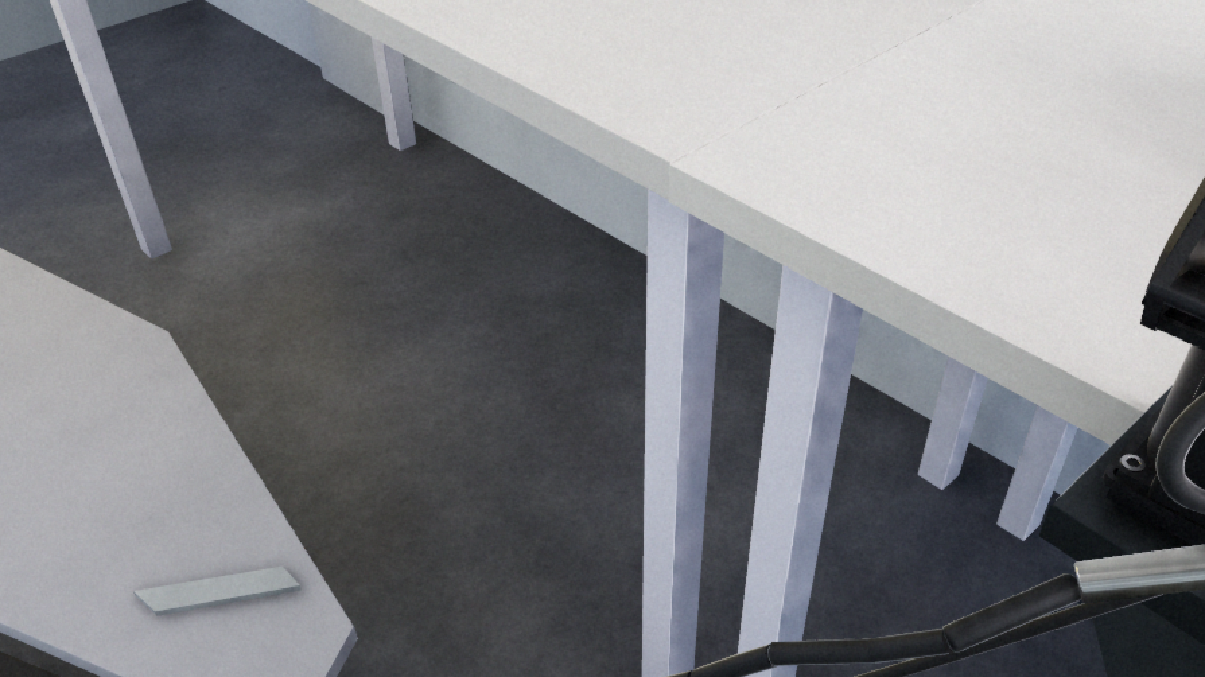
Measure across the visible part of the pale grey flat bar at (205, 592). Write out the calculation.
Real size: about 11.0 cm
Edges: (144, 603), (294, 578)
Apparent size = sqrt((294 - 144)^2 + (603 - 578)^2) = 152 px
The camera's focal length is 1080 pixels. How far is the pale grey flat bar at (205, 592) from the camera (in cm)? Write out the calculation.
Depth = focal length * real size / apparent size = 1080 * 11.0 / 152 = 78.2 cm
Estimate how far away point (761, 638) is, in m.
0.913
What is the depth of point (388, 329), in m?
1.700
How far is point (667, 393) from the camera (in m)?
0.842
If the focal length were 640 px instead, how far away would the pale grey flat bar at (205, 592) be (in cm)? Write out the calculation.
Depth = focal length * real size / apparent size = 640 * 11.0 / 152 = 46.3 cm
